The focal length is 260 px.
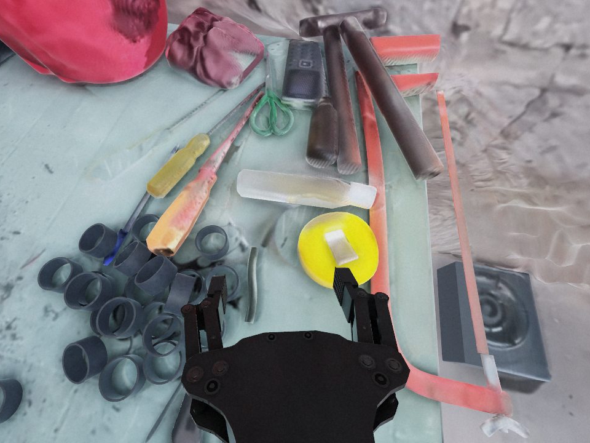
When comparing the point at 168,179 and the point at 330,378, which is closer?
the point at 330,378

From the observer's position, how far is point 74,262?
20.9 centimetres

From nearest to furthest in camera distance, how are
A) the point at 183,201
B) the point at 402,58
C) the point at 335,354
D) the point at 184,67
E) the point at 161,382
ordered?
the point at 335,354
the point at 161,382
the point at 183,201
the point at 184,67
the point at 402,58

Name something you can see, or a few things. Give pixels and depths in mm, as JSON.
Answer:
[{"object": "maroon rag", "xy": [195, 54], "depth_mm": 316}, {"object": "dark brown rod", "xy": [360, 47], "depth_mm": 316}, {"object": "red hacksaw", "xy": [471, 400], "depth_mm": 203}, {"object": "yellow tape measure", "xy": [317, 259], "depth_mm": 212}, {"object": "dark grey ring", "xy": [215, 255], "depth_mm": 224}, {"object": "orange screwdriver", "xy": [171, 240], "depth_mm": 201}]

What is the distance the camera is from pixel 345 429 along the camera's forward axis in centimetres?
8.7

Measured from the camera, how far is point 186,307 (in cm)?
13.3

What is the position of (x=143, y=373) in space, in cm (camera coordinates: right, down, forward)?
(-11.7, 11.6, 18.4)

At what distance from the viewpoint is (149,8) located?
11.12 inches

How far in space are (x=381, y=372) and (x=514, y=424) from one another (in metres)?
0.171

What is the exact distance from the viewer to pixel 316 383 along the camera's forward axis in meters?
0.100

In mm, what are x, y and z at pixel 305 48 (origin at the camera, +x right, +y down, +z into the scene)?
(11, -239, 360)

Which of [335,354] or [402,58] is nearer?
[335,354]

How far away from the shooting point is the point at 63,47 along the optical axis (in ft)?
0.833

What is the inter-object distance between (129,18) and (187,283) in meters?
0.305

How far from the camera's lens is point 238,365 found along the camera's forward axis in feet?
0.338

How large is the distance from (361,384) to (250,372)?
0.042 meters

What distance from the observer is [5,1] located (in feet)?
0.715
